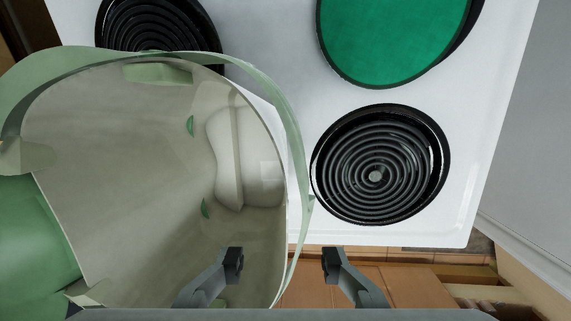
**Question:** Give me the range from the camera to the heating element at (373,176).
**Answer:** 315 millimetres.

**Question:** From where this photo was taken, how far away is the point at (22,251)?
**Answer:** 133 millimetres.

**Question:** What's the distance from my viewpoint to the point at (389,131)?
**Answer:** 287 millimetres.

